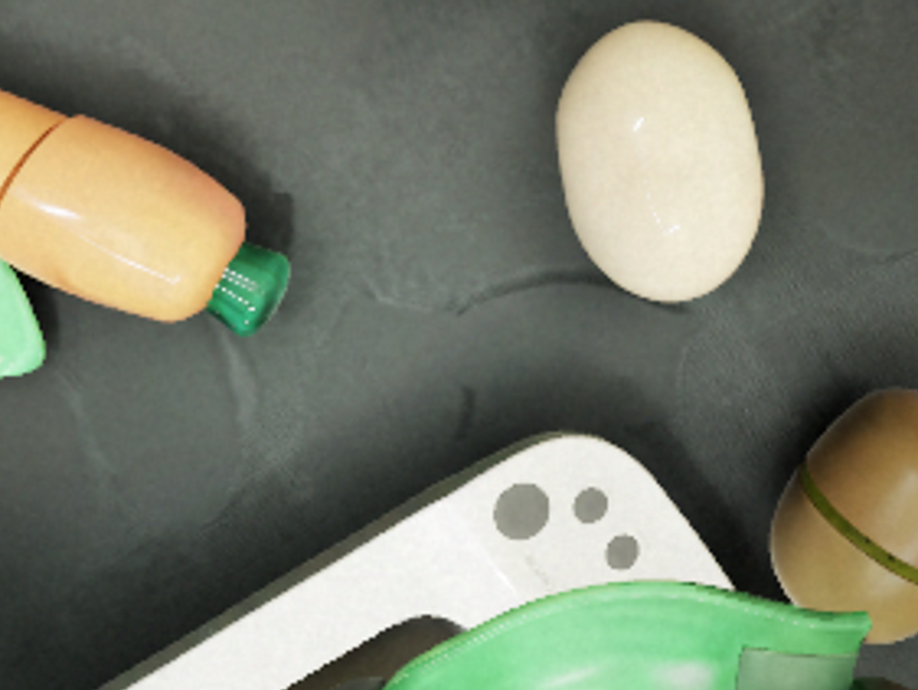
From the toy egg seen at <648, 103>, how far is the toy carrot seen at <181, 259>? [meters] 0.102
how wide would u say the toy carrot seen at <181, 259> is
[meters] 0.034
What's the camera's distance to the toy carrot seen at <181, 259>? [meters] 0.221
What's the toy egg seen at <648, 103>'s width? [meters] 0.042
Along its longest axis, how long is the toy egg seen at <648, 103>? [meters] 0.059
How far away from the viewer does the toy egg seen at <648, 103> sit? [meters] 0.213
